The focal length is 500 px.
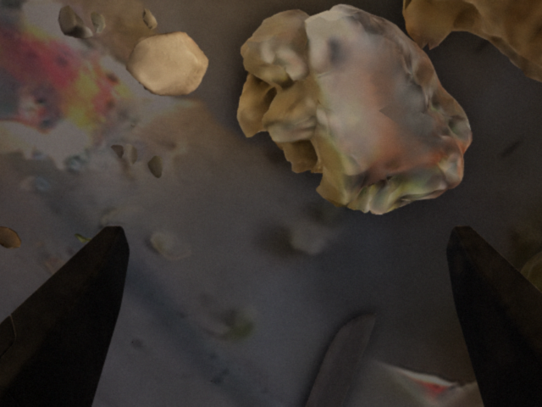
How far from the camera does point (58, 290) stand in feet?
0.352

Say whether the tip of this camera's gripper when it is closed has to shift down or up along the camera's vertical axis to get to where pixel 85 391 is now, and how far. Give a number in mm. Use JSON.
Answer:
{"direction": "down", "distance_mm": 33}

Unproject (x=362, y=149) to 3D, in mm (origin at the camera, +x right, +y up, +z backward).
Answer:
(29, 17, -153)

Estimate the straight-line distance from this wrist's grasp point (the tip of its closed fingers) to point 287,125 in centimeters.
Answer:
3.9

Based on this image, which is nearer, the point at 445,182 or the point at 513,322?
the point at 513,322

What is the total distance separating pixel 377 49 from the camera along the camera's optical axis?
5.77 inches

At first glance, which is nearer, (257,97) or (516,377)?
(516,377)

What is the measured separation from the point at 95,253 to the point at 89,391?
3.1 centimetres

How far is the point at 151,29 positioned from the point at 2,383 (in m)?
0.133

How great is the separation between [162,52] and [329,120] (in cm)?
6.9

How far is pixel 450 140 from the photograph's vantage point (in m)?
0.161

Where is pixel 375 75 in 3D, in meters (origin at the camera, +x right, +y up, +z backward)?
(0.032, 0.038, -0.148)

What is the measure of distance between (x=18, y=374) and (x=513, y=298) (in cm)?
9.7

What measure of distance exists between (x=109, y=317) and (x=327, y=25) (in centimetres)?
9.8

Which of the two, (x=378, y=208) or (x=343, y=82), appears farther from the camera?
(x=378, y=208)

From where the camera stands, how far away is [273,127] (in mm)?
153

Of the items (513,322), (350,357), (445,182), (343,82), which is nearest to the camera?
(513,322)

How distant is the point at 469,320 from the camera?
0.385ft

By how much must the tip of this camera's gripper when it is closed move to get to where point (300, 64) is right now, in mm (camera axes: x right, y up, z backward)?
(4, 52, -17)

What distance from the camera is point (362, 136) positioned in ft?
0.499

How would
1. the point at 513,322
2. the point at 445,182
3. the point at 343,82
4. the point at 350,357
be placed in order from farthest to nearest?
1. the point at 350,357
2. the point at 445,182
3. the point at 343,82
4. the point at 513,322

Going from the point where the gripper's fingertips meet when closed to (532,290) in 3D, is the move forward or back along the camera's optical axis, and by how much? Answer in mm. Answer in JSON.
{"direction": "back", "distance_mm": 28}

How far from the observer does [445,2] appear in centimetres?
15.2

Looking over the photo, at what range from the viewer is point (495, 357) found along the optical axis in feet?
0.348

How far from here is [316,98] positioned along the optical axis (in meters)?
0.151

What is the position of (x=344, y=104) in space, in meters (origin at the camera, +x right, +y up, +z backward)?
(0.022, 0.030, -0.148)

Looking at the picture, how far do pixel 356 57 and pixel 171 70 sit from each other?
2.74 inches
